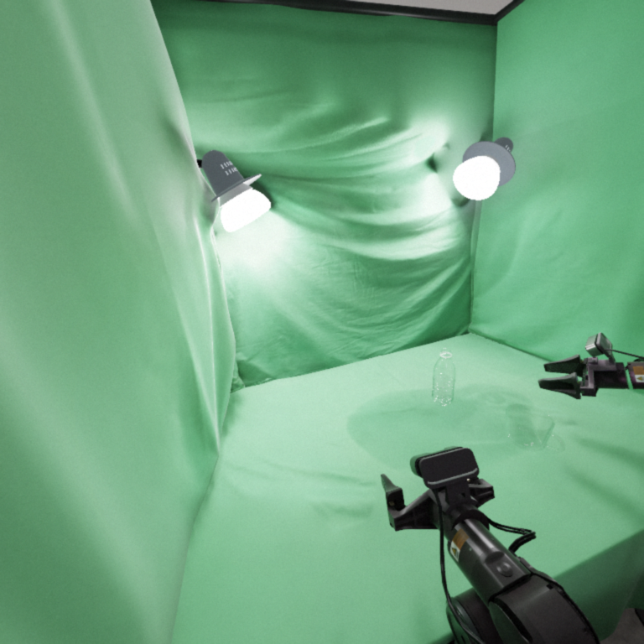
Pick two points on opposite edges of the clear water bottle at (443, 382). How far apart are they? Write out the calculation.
Physical span ~ 17.7 cm
Edges: (442, 405), (445, 348)
Span in the image = sqrt((445 - 442)**2 + (405 - 348)**2) = 57 px
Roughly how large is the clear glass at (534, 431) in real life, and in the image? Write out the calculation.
Physical span ~ 10.3 cm
Edges: (534, 451), (535, 407)
Span in the image = sqrt((535 - 534)**2 + (451 - 407)**2) = 44 px
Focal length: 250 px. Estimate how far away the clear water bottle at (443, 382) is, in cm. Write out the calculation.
Distance = focal length * physical span / span in the image = 250 * 17.7 / 57 = 77.6 cm
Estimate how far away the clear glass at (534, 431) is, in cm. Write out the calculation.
Distance = focal length * physical span / span in the image = 250 * 10.3 / 44 = 58.5 cm
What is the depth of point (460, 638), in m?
0.28
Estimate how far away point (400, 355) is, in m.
1.08
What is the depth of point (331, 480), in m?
0.58
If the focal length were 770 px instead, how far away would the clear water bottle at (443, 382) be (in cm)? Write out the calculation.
Distance = focal length * physical span / span in the image = 770 * 17.7 / 57 = 239.1 cm
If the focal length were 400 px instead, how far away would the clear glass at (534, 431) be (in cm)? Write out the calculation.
Distance = focal length * physical span / span in the image = 400 * 10.3 / 44 = 93.6 cm
